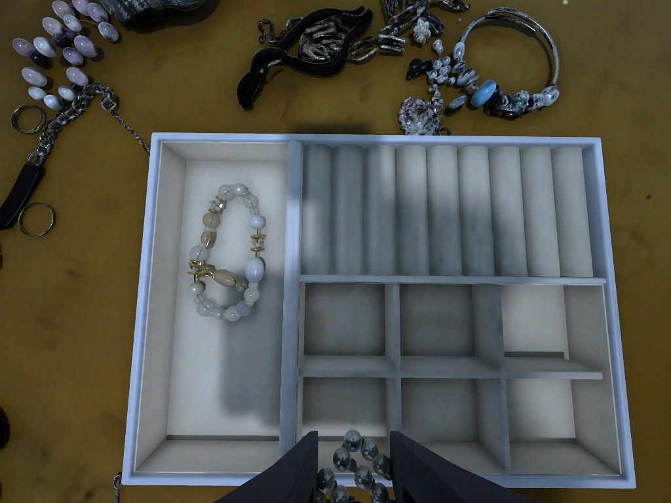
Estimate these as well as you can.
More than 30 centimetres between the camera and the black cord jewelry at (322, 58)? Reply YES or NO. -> NO.
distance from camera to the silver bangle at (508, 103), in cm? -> Roughly 12.8 centimetres.
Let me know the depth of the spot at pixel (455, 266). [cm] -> Roughly 11.0 centimetres.
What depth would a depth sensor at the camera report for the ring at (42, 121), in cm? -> Roughly 13.7 centimetres.
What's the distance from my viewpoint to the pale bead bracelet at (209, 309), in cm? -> Roughly 11.9 centimetres.
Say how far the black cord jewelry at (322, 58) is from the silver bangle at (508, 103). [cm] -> Roughly 10.6 centimetres.
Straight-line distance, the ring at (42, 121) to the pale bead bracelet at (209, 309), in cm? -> Roughly 15.0 centimetres.
